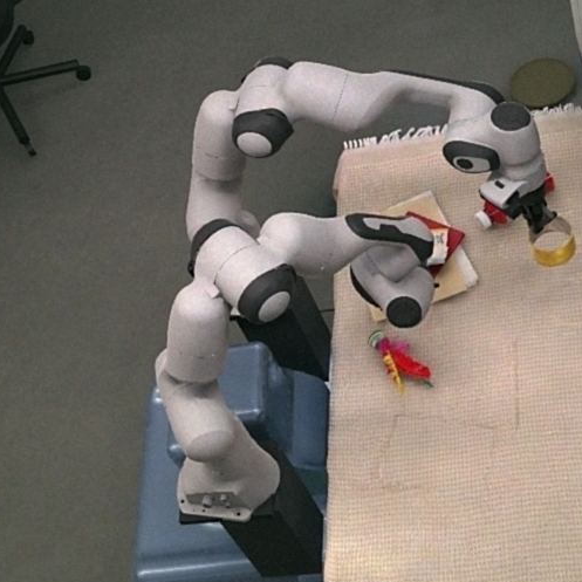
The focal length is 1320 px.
Which of these is closer to the viewer: the feathered shuttlecock at (381, 343) or the round disc at (543, 77)?

The feathered shuttlecock.

So how far is the beige stationery at (459, 264) from pixel (383, 518) in metres?

0.62m.

Need depth of the beige stationery at (459, 264) from the camera. Give it in metres.

2.92m.

how far is it the feathered shuttlecock at (381, 343) to the yellow tape roll at (562, 258)
Give it in metres.

0.45m.

How far from the camera would you say the yellow tape roll at (562, 258) is in metres?

2.61m.

More than 1.6m between the camera and pixel (224, 420)? (yes/no)

Yes.

